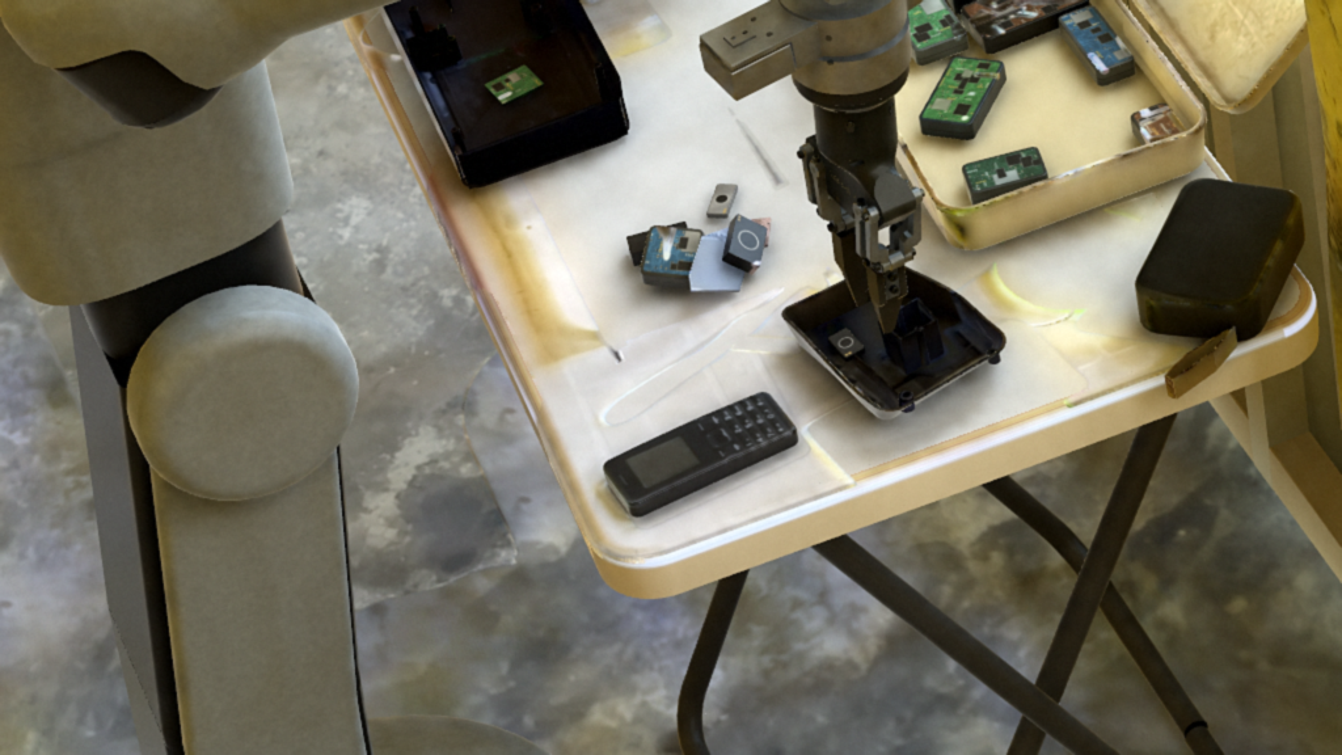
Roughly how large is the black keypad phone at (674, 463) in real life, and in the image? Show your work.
True size: about 12.1 cm
Opposite edges: (614, 492), (784, 413)
Size in pixels = sqrt((784 - 614)^2 + (492 - 413)^2) = 187 px
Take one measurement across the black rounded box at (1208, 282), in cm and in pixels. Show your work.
True size: about 8.7 cm
Opposite edges: (1149, 253), (1271, 314)
Size in pixels = sqrt((1271 - 1149)^2 + (314 - 253)^2) = 136 px
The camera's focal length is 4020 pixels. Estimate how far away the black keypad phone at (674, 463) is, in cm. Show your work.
Distance = focal length * true size / size in pixels = 4020 * 12.1 / 187 = 260.1 cm
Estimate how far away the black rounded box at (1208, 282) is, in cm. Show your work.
Distance = focal length * true size / size in pixels = 4020 * 8.7 / 136 = 257.2 cm
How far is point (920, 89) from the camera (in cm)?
280.5
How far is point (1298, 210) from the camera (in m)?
2.59
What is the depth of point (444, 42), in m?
2.94
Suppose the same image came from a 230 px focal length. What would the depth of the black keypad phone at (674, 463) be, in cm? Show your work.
Distance = focal length * true size / size in pixels = 230 * 12.1 / 187 = 14.9 cm
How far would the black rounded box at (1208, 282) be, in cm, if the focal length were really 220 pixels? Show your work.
Distance = focal length * true size / size in pixels = 220 * 8.7 / 136 = 14.1 cm
